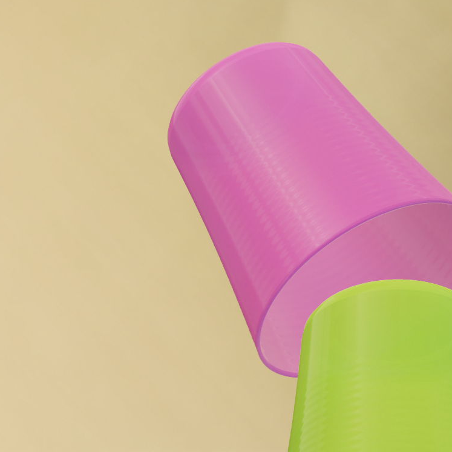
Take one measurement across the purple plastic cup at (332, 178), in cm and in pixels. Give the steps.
Physical span: about 6.1 cm
Endpoints: (213, 243), (399, 143)
Apparent span = sqrt((399 - 213)^2 + (243 - 143)^2) = 211 px
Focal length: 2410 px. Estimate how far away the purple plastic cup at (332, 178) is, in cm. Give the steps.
Depth = focal length * physical span / apparent span = 2410 * 6.1 / 211 = 69.7 cm
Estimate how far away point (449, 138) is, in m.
0.764
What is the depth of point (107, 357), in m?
0.722
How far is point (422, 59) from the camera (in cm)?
77.8
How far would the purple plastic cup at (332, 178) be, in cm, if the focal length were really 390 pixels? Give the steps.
Depth = focal length * physical span / apparent span = 390 * 6.1 / 211 = 11.3 cm
